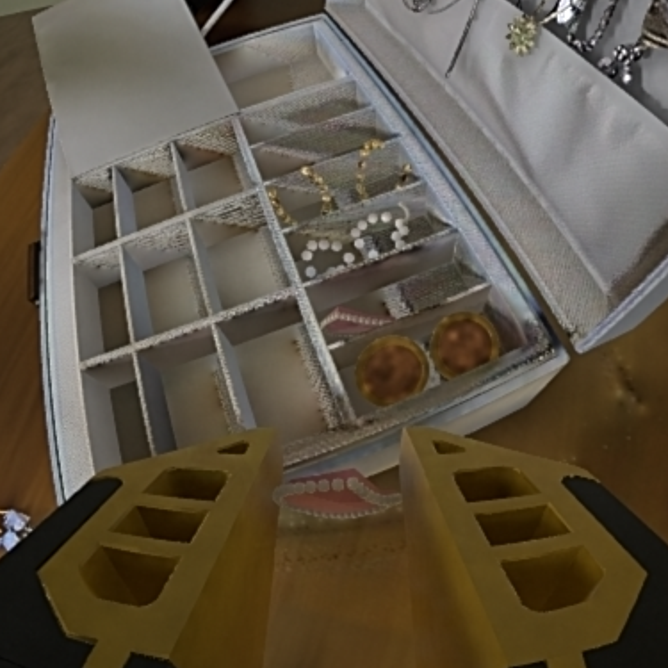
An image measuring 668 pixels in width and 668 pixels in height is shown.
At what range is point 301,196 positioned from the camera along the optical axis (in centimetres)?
19.5

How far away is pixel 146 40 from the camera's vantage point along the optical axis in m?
0.208

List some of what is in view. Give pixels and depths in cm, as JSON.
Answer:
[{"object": "pink earring", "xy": [348, 497], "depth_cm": 8.7}]

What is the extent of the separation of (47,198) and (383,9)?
198 mm

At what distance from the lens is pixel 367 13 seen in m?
0.230

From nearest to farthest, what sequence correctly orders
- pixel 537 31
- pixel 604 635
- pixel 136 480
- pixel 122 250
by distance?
1. pixel 604 635
2. pixel 136 480
3. pixel 537 31
4. pixel 122 250

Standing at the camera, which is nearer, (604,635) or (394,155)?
(604,635)

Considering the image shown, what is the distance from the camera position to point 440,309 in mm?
156

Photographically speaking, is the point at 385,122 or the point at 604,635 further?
the point at 385,122

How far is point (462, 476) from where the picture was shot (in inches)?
2.90

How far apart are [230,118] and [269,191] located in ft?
0.181

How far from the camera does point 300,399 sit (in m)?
0.167

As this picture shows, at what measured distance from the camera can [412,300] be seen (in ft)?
0.586

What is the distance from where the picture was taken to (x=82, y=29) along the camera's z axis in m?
0.211

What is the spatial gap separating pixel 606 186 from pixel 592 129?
0.018m

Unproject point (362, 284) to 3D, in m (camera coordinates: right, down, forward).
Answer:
(0.010, -0.018, 0.174)

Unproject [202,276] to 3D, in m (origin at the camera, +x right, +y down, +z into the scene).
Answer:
(-0.047, -0.020, 0.166)
